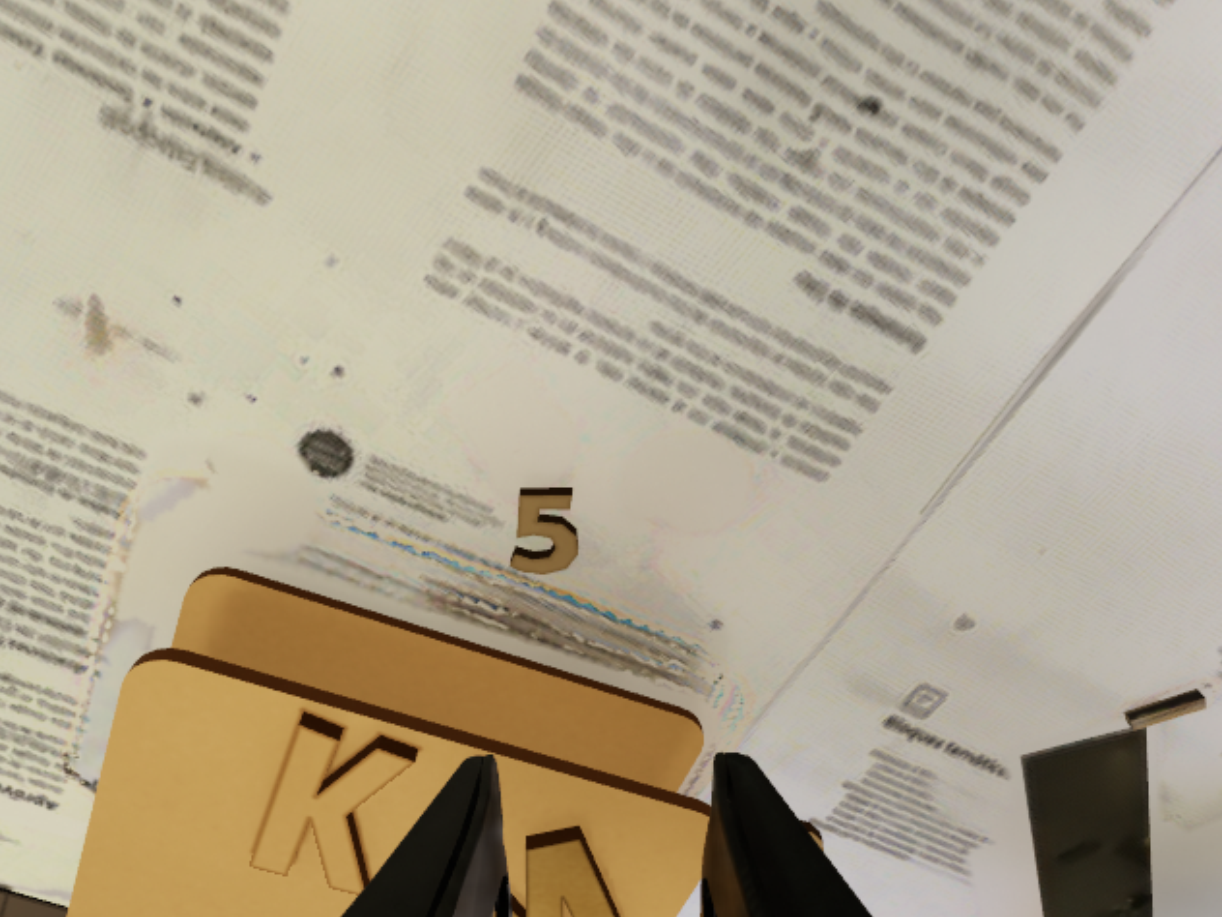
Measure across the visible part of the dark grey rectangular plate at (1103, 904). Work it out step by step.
Real span ≈ 2.4 cm
Edges: (1038, 887), (1150, 871)
Span in the image = √((1150 − 1038)² + (887 − 871)²) = 113 px
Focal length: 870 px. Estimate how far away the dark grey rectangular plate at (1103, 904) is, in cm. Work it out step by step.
Depth = focal length × real span / span in the image = 870 × 2.4 / 113 = 18.5 cm
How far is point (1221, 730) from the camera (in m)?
0.172
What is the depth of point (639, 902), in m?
0.153
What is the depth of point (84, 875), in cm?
14.6
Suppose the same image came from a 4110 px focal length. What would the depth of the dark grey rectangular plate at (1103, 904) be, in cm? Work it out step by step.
Depth = focal length × real span / span in the image = 4110 × 2.4 / 113 = 87.3 cm
